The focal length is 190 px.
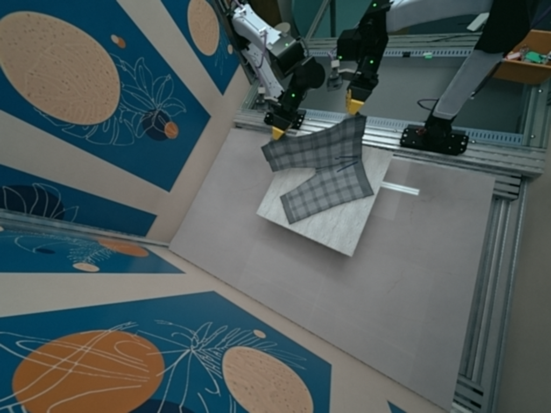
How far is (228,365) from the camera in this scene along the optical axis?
0.33 meters

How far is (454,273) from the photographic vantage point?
58.2cm

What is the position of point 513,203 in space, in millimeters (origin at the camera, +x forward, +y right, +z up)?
(637, 783, 10)

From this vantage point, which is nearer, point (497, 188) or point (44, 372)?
point (44, 372)

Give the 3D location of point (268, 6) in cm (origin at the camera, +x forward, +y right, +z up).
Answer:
(121.4, -4.6, 125.9)

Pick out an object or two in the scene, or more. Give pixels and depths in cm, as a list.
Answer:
- board (343, 226): 62.3 cm
- short trousers (328, 151): 65.3 cm

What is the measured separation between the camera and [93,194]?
0.63m

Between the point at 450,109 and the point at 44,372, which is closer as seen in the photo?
the point at 44,372

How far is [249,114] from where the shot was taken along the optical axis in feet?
3.41

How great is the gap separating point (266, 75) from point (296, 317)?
88.9 cm

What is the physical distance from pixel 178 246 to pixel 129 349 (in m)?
0.68

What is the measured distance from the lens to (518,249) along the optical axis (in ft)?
1.96

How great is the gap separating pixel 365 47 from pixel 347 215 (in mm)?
475

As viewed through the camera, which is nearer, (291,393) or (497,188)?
(291,393)

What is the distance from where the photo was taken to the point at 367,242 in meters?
0.68

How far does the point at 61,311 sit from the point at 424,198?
3.082ft

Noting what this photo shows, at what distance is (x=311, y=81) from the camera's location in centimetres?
49.6

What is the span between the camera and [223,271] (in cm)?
80.2
